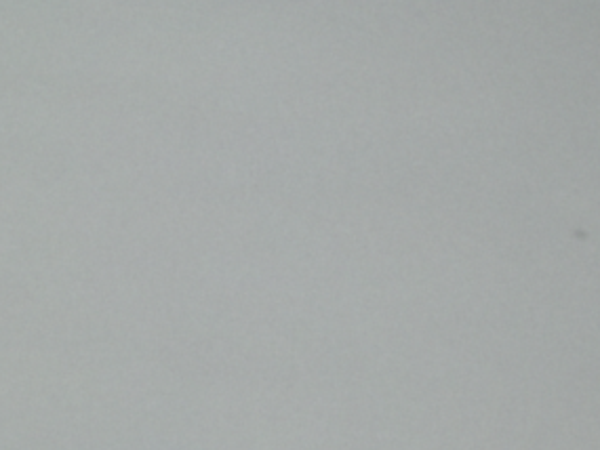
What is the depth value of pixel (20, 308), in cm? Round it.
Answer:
30cm
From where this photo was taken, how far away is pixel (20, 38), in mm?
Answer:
385mm
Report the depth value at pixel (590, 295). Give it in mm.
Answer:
293mm
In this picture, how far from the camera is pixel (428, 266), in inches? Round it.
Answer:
12in
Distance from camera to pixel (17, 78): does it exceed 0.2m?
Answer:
Yes
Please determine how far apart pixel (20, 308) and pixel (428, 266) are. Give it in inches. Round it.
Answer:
5in
